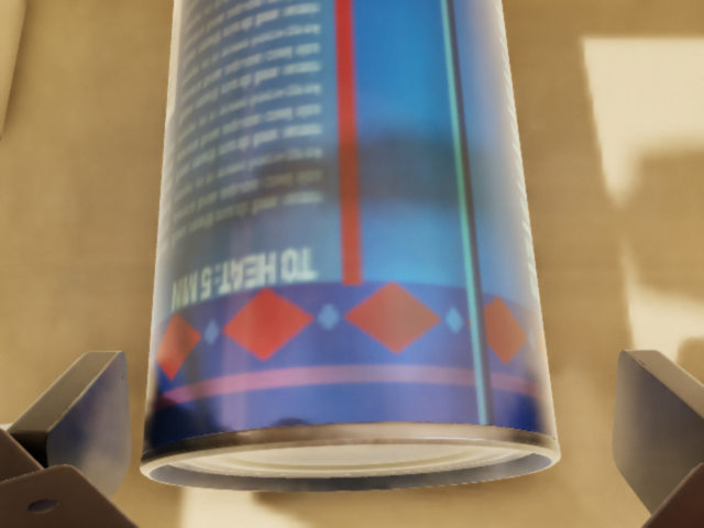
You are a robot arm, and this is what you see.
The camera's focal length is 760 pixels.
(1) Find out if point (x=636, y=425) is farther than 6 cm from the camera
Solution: Yes.
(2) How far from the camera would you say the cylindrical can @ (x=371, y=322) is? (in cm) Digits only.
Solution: 10.9
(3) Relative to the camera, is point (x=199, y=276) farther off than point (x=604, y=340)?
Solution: No.
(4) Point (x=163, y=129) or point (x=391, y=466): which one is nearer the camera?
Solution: point (x=391, y=466)
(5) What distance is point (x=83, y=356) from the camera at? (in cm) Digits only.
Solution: 12.7
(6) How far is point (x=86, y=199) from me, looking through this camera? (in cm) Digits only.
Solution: 19.7
